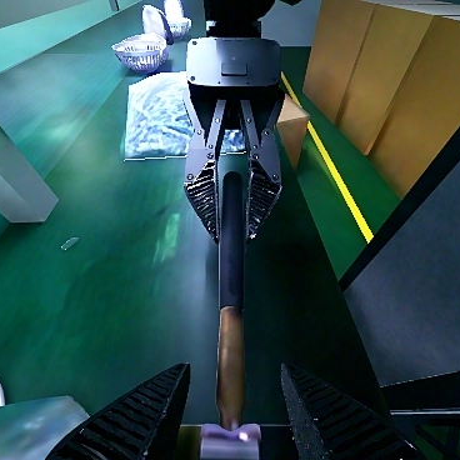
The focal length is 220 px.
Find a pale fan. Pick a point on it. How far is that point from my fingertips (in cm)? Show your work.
Where the fingertips would meet: pixel (235, 366), depth ≈ 10.9 cm
Pale fan: pixel (159, 41), depth ≈ 67.1 cm
Forward = object depth - fingertip depth = 67.1 - 10.9 = 56.2 cm
Right of the fingertips ≈ -23.0 cm
Down from the fingertips ≈ -66.5 cm
Straight-line distance = √(forward² + right² + down²) = √(56.2² + (-23.0)² + (-66.5)²) = 90.1 cm
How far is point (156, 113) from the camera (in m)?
0.425
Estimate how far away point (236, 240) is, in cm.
17.1
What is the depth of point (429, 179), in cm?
16.4
